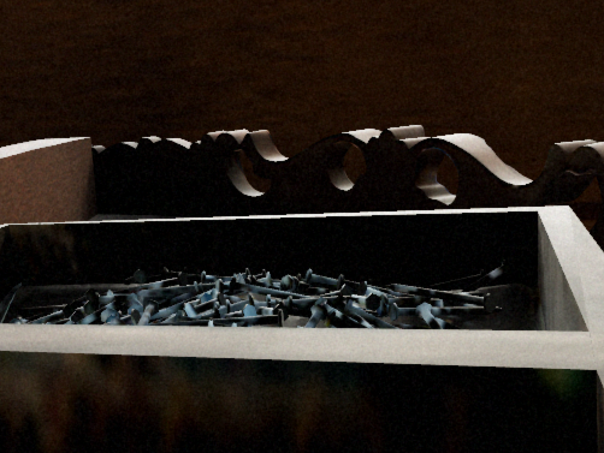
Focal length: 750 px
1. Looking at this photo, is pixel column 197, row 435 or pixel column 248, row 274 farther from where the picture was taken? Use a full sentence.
Of pixel column 197, row 435 and pixel column 248, row 274, the more remote from the camera is pixel column 248, row 274.
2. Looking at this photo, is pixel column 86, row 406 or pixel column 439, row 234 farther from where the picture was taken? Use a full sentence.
Of pixel column 86, row 406 and pixel column 439, row 234, the more remote from the camera is pixel column 439, row 234.
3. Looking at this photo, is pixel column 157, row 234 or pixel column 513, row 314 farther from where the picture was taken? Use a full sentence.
Of pixel column 157, row 234 and pixel column 513, row 314, the more remote from the camera is pixel column 157, row 234.
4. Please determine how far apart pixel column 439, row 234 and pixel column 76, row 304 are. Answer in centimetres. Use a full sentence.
The actual distance between pixel column 439, row 234 and pixel column 76, row 304 is close to 8.2 centimetres.
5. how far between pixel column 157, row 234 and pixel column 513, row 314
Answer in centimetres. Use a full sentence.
As the crow flies, pixel column 157, row 234 to pixel column 513, row 314 is 8.7 centimetres.
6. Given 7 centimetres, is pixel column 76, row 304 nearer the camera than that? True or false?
False
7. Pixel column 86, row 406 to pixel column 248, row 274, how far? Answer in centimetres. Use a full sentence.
The distance separating pixel column 86, row 406 and pixel column 248, row 274 is roughly 7.6 centimetres.
